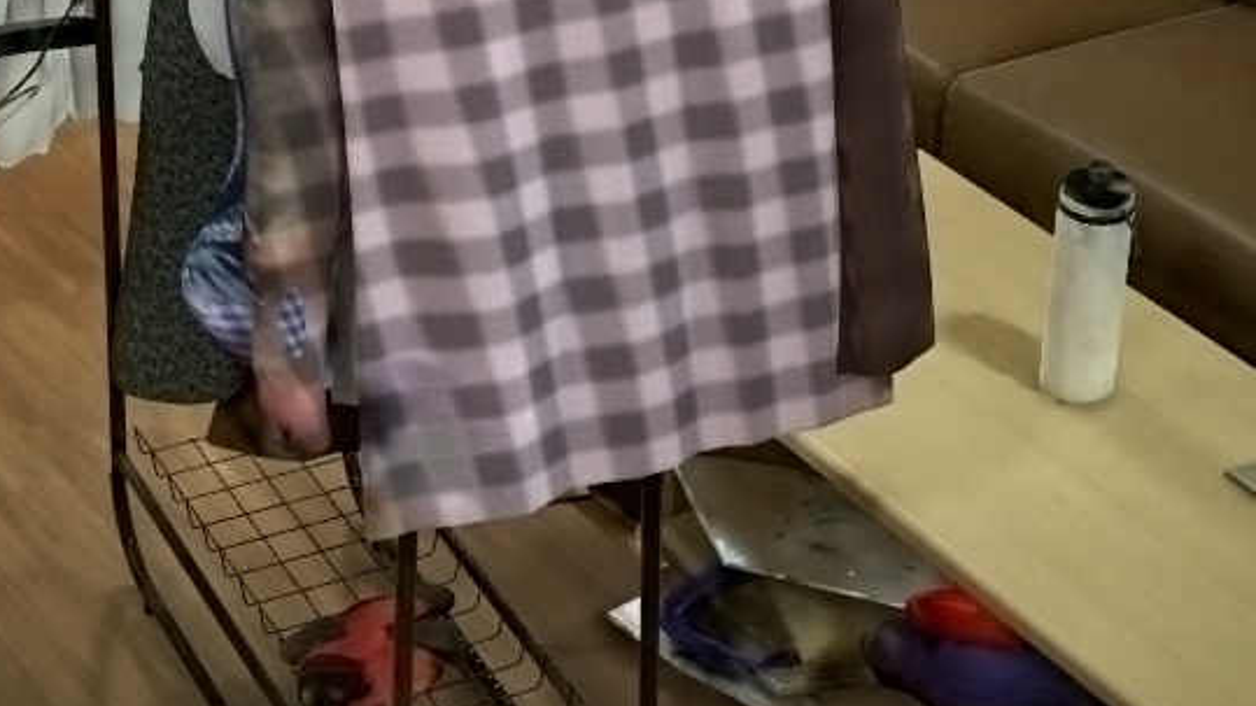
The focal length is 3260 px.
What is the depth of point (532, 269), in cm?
284.7
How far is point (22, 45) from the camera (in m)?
2.75
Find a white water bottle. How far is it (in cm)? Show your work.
Position in the image: (1087, 271)
Endpoints: (1048, 277), (1125, 285)
Size in the image = sqrt((1125 - 1048)^2 + (285 - 277)^2) = 77 px
Actual size ≈ 7.8 cm
Distance from the camera = focal length * actual size / size in the image = 3260 * 7.8 / 77 = 330.2 cm
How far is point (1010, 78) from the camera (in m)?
4.08
